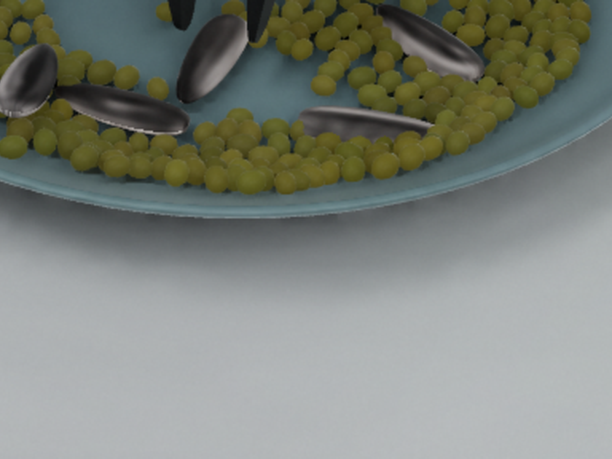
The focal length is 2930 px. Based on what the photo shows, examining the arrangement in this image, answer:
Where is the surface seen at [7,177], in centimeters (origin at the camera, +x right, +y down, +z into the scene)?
(-5.1, -0.9, 50.4)

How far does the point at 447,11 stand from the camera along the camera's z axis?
57.6 centimetres

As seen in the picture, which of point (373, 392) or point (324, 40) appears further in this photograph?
point (324, 40)

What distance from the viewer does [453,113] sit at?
1.781 feet

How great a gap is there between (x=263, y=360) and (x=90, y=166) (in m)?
0.050

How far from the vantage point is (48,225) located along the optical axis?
0.531 m

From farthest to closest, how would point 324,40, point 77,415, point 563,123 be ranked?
1. point 324,40
2. point 563,123
3. point 77,415

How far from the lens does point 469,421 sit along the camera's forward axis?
49.3 cm

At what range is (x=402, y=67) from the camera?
22.09 inches

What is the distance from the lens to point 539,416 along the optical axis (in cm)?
49.4

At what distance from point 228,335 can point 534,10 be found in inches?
4.10

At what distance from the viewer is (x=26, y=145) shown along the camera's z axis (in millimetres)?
520

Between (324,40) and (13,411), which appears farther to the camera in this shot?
(324,40)

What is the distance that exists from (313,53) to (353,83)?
15 millimetres

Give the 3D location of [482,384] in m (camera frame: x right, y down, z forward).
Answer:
(0.030, 0.026, 0.500)

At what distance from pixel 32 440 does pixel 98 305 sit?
3.6 centimetres

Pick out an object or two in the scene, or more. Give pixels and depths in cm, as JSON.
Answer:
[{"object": "sunflower seed", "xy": [201, 54], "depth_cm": 55.4}]

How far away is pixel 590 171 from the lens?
54.6cm
